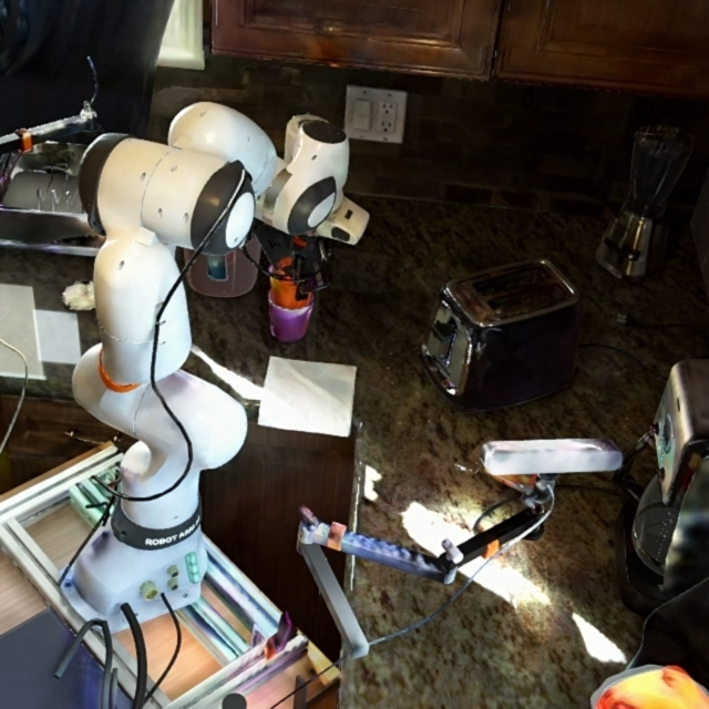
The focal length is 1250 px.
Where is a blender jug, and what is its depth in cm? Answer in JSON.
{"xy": [654, 168], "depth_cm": 224.0}
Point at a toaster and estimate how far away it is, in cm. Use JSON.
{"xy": [489, 360], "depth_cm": 201.4}
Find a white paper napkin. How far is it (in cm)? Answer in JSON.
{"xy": [291, 389], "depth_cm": 210.1}
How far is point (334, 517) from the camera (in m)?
2.270
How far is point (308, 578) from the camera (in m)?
2.402
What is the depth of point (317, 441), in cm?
214.0
